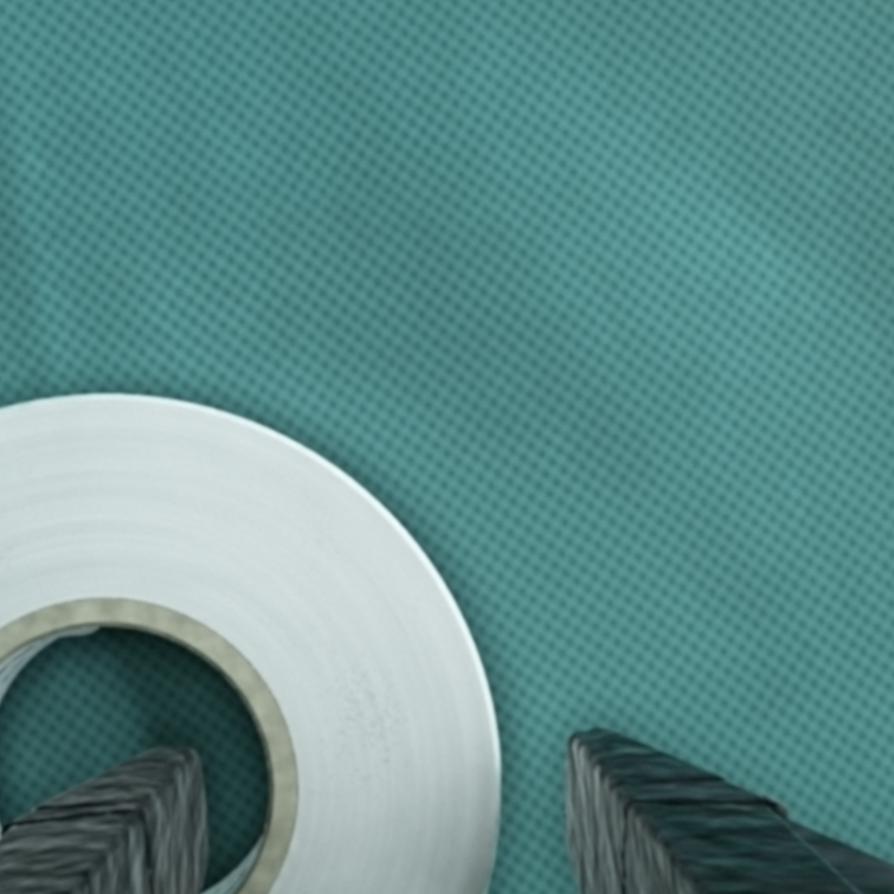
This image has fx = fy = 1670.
distance gripper fingertips→pixel (886, 231)? No need to be exact.
=> approx. 3 in
Compute the lateral displacement of pixel (868, 846) from the center of the fingertips. No need to be exact.
=> 2 in to the right
on the wrist cam picture how far up or down is pixel (522, 145) from where the fingers aim
No need to be exact.
=> 2 in up
Gripper vs pixel (868, 846) in the camera picture: move up or move down to point straight at it?
=> down
